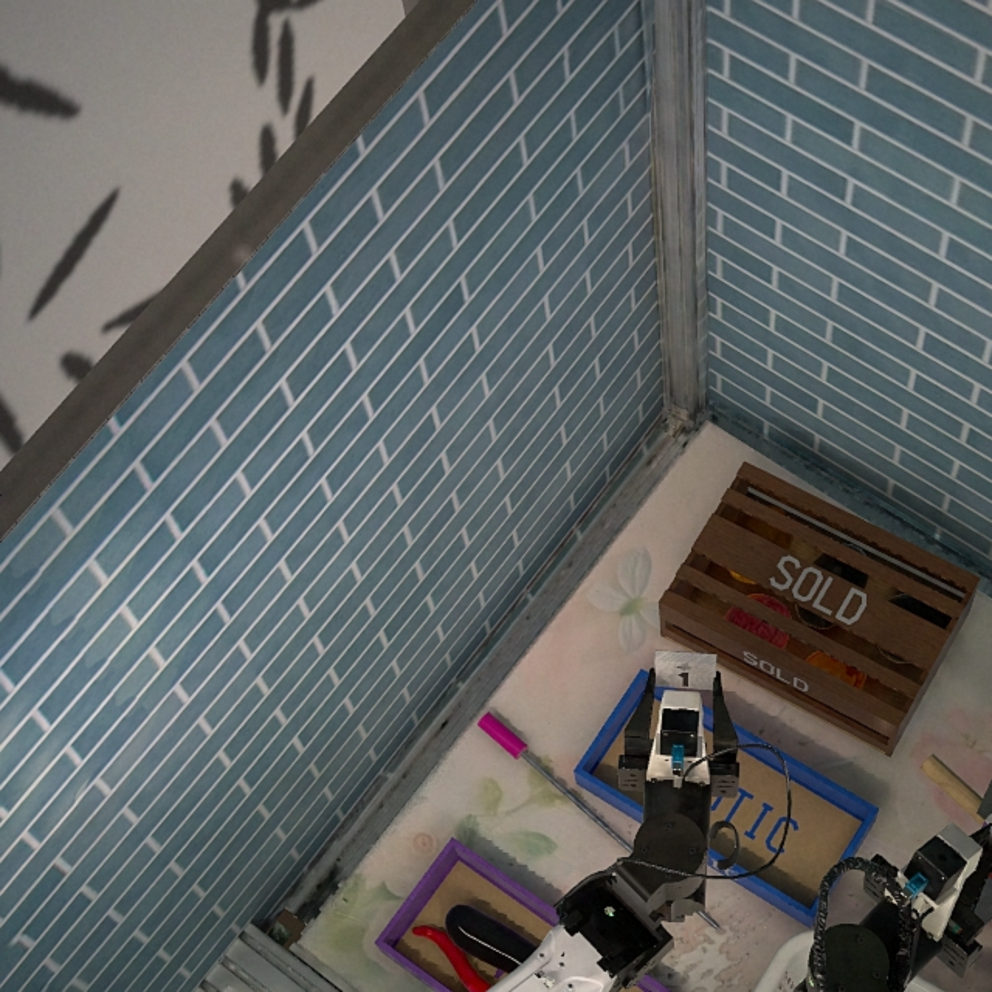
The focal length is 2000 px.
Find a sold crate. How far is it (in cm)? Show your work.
Position in the image: (912, 637)
Edges: (695, 541), (938, 669)
Size in the image = √((938 - 695)² + (669 - 541)²) = 275 px
Real size ≈ 26.7 cm
Depth = focal length × real size / size in the image = 2000 × 26.7 / 275 = 194.2 cm
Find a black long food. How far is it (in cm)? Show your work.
Position in the image: (471, 927)
Edges: (477, 957), (497, 920)
Size in the image = √((497 - 477)² + (957 - 920)²) = 42 px
Real size ≈ 4.0 cm
Depth = focal length × real size / size in the image = 2000 × 4.0 / 42 = 190.5 cm
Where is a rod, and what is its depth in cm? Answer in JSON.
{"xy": [510, 741], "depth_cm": 201.9}
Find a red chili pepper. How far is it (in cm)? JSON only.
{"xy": [465, 974], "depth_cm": 191.9}
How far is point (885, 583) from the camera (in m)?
1.97
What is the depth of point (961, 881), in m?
1.45
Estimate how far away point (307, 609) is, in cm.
165.9
